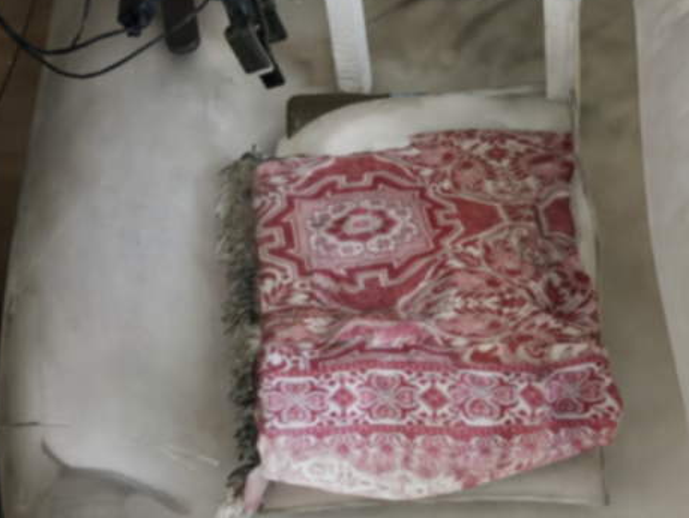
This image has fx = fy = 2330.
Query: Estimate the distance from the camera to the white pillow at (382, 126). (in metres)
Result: 2.42
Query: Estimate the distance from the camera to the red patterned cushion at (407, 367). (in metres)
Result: 2.16
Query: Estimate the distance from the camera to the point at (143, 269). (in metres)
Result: 2.38
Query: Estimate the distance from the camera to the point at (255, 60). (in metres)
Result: 2.37
